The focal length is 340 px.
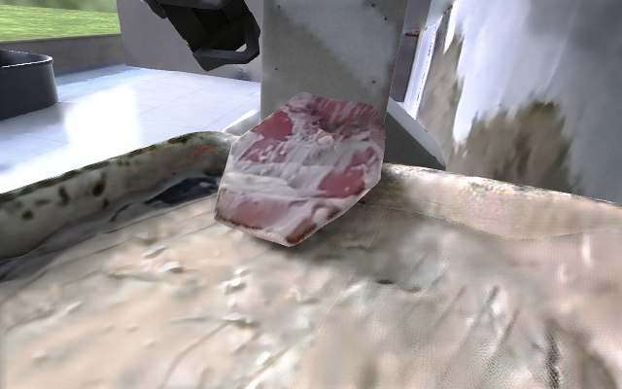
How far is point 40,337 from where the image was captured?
4.71 inches

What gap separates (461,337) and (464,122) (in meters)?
1.02

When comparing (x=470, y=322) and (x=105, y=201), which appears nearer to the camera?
(x=470, y=322)

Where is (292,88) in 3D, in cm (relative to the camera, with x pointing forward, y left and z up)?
(48.6, 2.7, 15.1)

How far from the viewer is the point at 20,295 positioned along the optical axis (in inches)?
5.28

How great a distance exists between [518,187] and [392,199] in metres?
0.07

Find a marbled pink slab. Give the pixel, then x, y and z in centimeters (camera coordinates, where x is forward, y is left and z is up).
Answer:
(303, 157), at (21.3, 0.5, 2.3)

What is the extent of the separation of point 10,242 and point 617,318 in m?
0.28

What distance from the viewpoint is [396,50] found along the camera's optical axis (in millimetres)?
440

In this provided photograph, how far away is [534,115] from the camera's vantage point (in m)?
0.61

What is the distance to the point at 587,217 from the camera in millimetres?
164

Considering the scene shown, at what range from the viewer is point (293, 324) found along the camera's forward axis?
0.467 ft

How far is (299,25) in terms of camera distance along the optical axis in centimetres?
44.7

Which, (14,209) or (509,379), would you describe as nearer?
(509,379)

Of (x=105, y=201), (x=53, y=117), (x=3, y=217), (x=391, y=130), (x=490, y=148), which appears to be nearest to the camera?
(x=3, y=217)

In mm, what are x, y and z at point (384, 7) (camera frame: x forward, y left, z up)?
(419, -90, 228)

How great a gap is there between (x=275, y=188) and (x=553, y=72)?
60.1cm

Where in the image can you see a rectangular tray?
(468, 192)

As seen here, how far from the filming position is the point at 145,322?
0.13 meters
